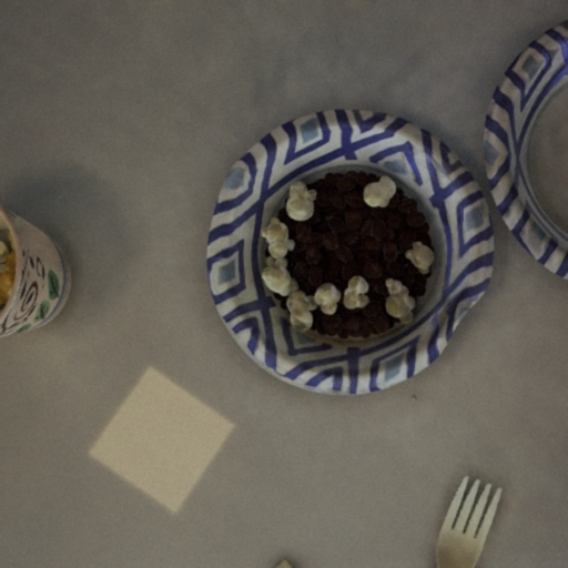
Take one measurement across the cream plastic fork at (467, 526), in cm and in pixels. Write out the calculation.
Actual size: about 2.4 cm
Opposite edges: (444, 518), (487, 533)
Size in pixels = sqrt((487 - 444)^2 + (533 - 518)^2) = 46 px
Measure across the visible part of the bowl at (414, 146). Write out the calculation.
Actual size: about 15.1 cm
Opposite edges: (260, 366), (428, 131)
Size in pixels = sqrt((428 - 260)^2 + (366 - 131)^2) = 289 px
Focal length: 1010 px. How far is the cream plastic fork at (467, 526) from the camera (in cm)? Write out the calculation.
Distance from the camera = focal length * actual size / size in pixels = 1010 * 2.4 / 46 = 52.7 cm
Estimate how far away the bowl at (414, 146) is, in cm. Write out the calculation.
Distance from the camera = focal length * actual size / size in pixels = 1010 * 15.1 / 289 = 52.8 cm
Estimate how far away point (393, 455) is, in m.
0.559
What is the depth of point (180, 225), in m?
0.580
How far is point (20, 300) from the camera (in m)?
0.491
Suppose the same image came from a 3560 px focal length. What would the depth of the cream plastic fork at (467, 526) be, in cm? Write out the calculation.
Distance from the camera = focal length * actual size / size in pixels = 3560 * 2.4 / 46 = 185.7 cm
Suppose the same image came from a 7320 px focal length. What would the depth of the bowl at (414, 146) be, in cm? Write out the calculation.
Distance from the camera = focal length * actual size / size in pixels = 7320 * 15.1 / 289 = 382.5 cm
